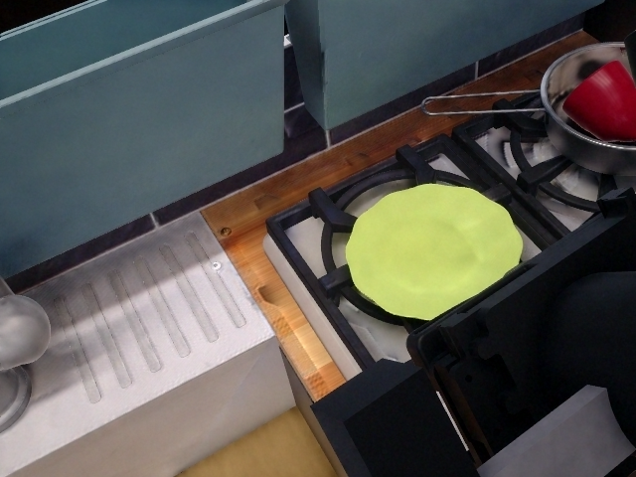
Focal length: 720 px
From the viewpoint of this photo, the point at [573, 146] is 42.1 centimeters away.
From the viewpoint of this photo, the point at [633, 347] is 19.3 centimeters away.
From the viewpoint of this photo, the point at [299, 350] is 41.1 centimeters away.
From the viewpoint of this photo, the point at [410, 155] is 45.6 centimeters away.
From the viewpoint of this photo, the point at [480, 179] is 45.1 centimeters away.
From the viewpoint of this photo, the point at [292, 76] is 45.1 centimeters away.
